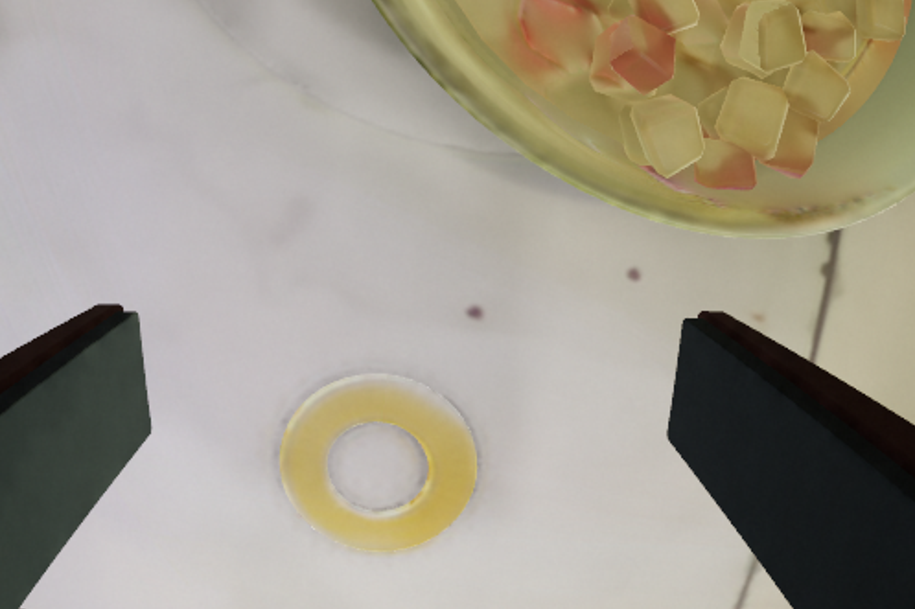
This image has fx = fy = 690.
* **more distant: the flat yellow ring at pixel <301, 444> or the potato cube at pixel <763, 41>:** The flat yellow ring
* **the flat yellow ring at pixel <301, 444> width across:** 6.9 cm
